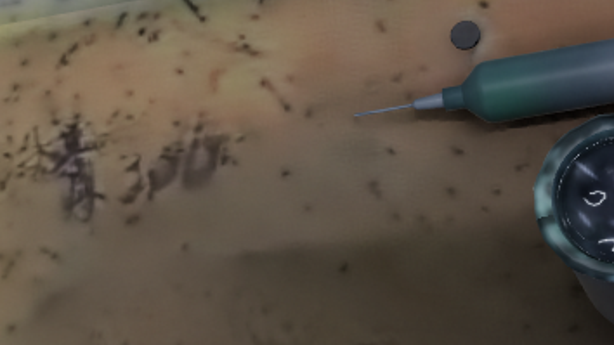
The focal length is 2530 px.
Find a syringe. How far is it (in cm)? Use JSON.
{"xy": [583, 82], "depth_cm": 103.7}
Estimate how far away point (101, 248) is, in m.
1.109
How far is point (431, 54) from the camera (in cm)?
109.1
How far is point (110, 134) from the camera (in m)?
1.128
